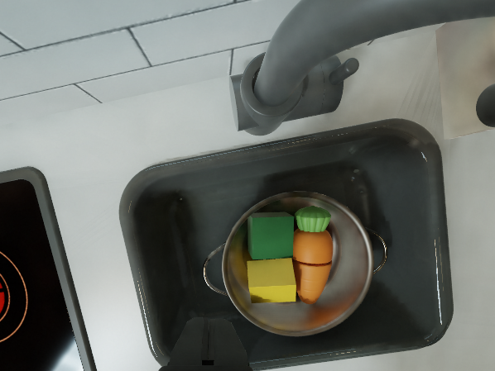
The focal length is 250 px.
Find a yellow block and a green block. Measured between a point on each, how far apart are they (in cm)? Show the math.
Yellow block: at (262, 278), depth ≈ 21.8 cm
Green block: at (280, 234), depth ≈ 22.2 cm
Gap in the image plane ≈ 4.1 cm
Depth gap = 22.2 - 21.8 = 0.4 cm
Distance = √(gap in the image plane² + depth gap²) = √(4.1² + 0.4²) = 4.1 cm
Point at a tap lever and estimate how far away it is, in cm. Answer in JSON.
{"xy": [336, 78], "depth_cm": 13.3}
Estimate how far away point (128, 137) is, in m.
0.19
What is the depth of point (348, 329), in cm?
22.0
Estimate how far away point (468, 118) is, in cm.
16.1
